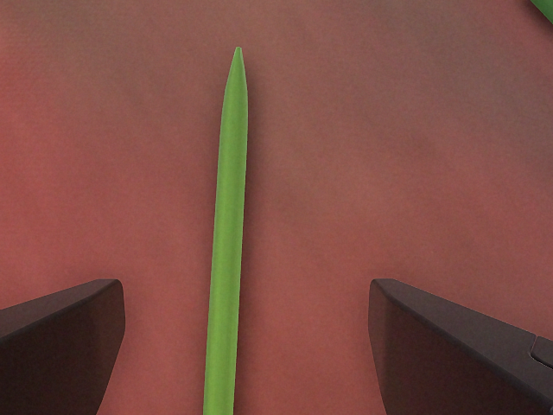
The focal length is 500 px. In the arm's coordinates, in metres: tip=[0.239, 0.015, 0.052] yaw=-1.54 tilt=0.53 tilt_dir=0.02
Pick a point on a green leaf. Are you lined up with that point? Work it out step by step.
Green leaf: at (238, 120)
Going straight down, the gripper lands at: (251, 316)
Error right in the image: about -0.004 m
Error up in the image: about 0.046 m
Image right, in the arm's axes = (cos(yaw), sin(yaw)) = (cos(-1.54), sin(-1.54)) = (0.031, -1.000)
Image up, in the arm's axes = (-sin(yaw), cos(yaw)) = (1.000, 0.031)
Move = error right * image right + error up * image up = -0.004 * (0.031, -1.000) + 0.046 * (1.000, 0.031) = (0.046, 0.005) m
New position = tip + move = (0.239, 0.015) + (0.046, 0.005) = (0.285, 0.020) m
Length of the move = sqrt(0.046^2 + 0.005^2) = 0.046 m
Lined up (within 0.02 m)? 0.046 >= 0.02, so no
